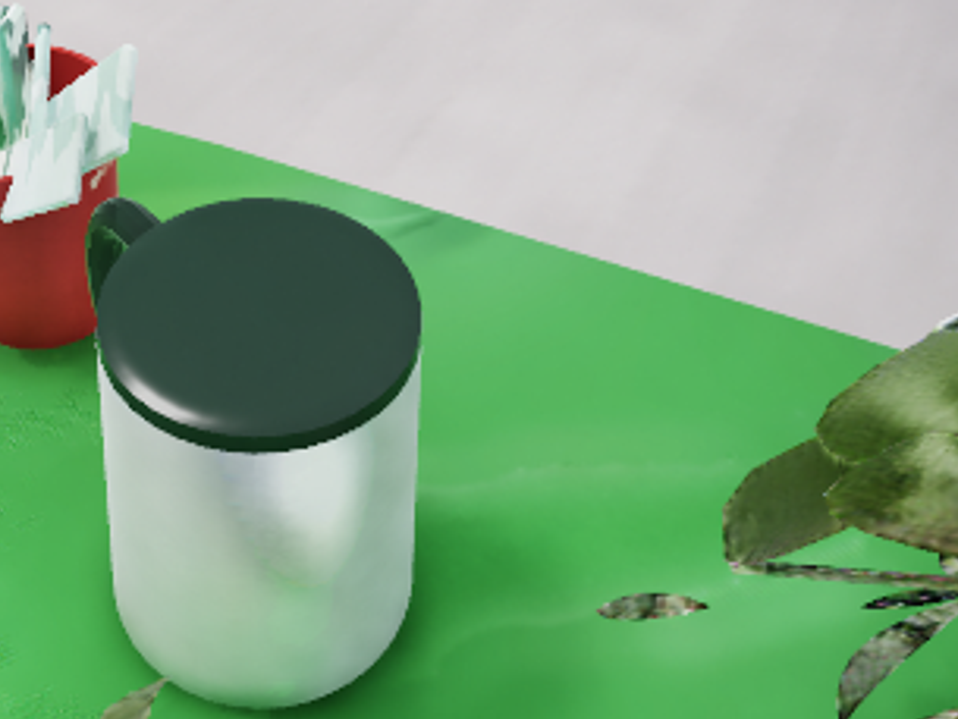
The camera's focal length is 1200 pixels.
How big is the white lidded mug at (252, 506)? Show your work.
Actual span ≈ 12.8 cm
Edge pixels: (252, 198), (252, 708)
Span in the image = 708 − 198 = 510 px
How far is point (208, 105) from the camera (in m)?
1.811
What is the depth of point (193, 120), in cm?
178.3
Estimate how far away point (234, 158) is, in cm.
47.5
